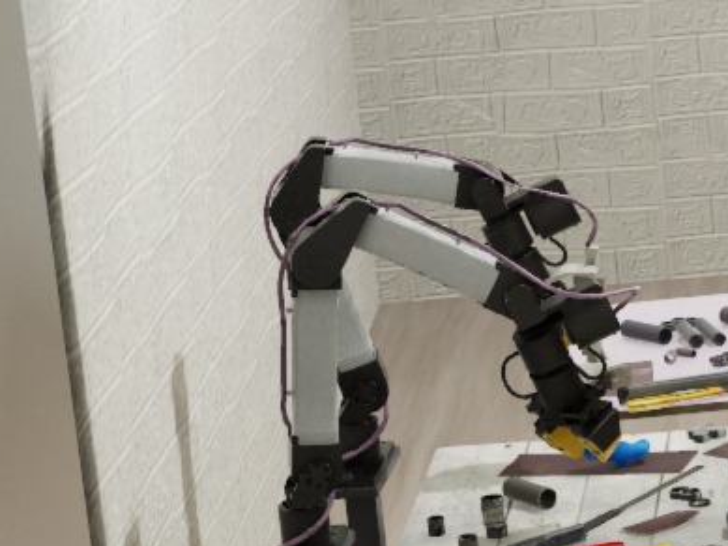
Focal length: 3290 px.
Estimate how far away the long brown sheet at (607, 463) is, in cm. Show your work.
Actual size ≈ 25.0 cm
Endpoints: (509, 465), (688, 462)
Size in the image = √((688 - 509)² + (465 - 462)²) = 179 px
Distance = focal length × actual size / size in the image = 3290 × 25.0 / 179 = 459.5 cm
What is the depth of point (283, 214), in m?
4.337
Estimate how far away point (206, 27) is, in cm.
489.1
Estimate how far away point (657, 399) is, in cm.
485.0
